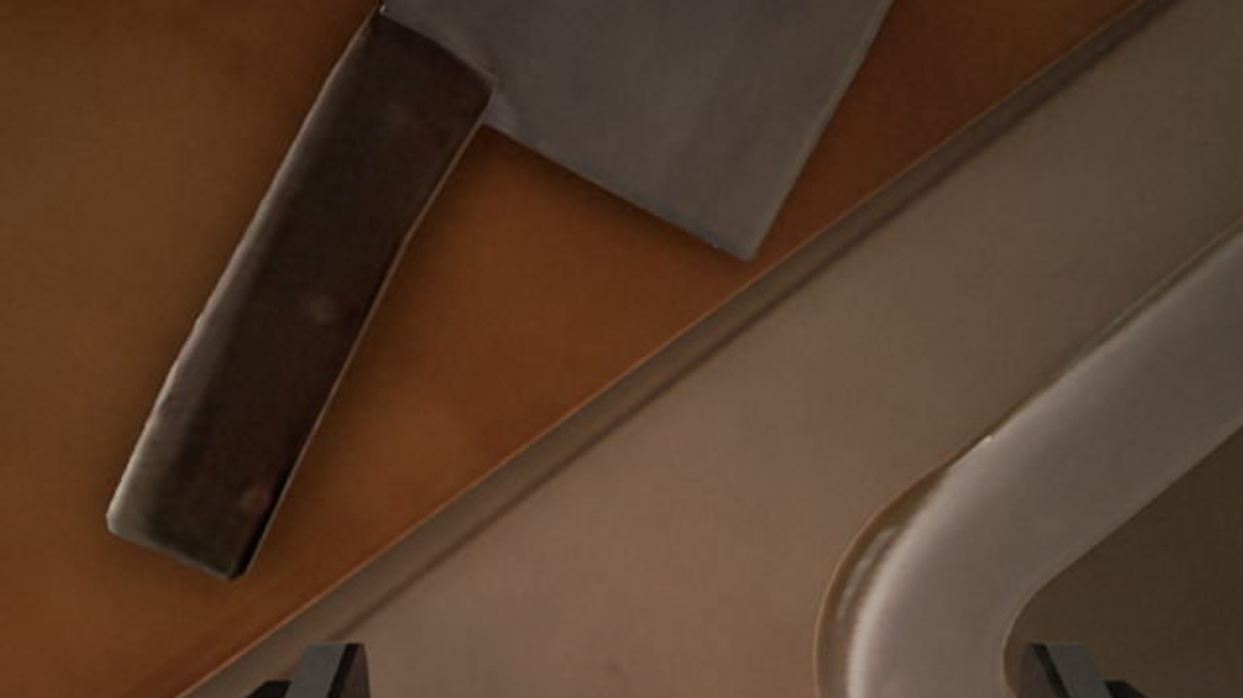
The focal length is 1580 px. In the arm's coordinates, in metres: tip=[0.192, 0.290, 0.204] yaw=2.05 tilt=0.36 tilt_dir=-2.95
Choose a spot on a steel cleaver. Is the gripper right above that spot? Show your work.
Steel cleaver: at (702, 148)
Where the gripper would land: (596, 554)
Error right in the picture ~ 0.023 m
Error up in the picture ~ 0.097 m
Picture right, in the arm's axes = (cos(yaw), sin(yaw)) = (cos(2.05), sin(2.05)) = (-0.461, 0.887)
Picture up, in the arm's axes = (-sin(yaw), cos(yaw)) = (-0.887, -0.461)
Move = error right * picture right + error up * picture up = 0.023 * (-0.461, 0.887) + 0.097 * (-0.887, -0.461) = (-0.097, -0.024) m
Goal = tip + move = (0.192, 0.290) + (-0.097, -0.024) = (0.095, 0.266) m
Length of the move = sqrt((-0.097)**2 + (-0.024)**2) = 0.100 m
Lined up (within 0.02 m)? 0.100 >= 0.02, so no
